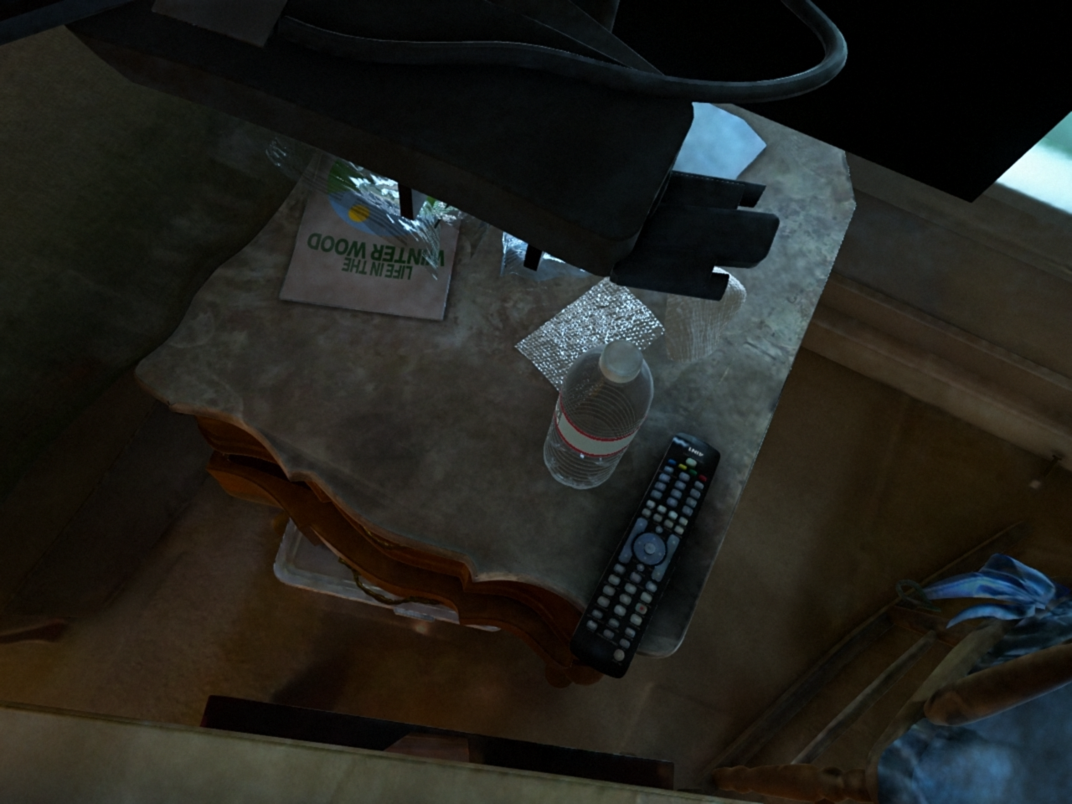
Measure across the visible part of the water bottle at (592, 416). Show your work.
Real span ~ 6.1 cm
Edges: (557, 401), (634, 435)
Span in the image = sqrt((634 - 557)**2 + (435 - 401)**2) = 84 px
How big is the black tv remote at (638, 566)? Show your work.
Real span ~ 21.1 cm
Edges: (592, 668), (698, 439)
Span in the image = sqrt((698 - 592)**2 + (668 - 439)**2) = 252 px
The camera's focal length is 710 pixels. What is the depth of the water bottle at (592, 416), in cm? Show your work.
Distance from the camera = focal length * real span / span in the image = 710 * 6.1 / 84 = 51.6 cm
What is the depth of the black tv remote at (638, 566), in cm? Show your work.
Distance from the camera = focal length * real span / span in the image = 710 * 21.1 / 252 = 59.4 cm
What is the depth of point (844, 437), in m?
1.277
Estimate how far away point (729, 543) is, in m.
1.181
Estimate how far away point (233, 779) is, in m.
0.379
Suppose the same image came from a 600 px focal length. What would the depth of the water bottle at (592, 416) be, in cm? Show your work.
Distance from the camera = focal length * real span / span in the image = 600 * 6.1 / 84 = 43.6 cm
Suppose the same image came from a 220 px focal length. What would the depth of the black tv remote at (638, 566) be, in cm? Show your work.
Distance from the camera = focal length * real span / span in the image = 220 * 21.1 / 252 = 18.4 cm
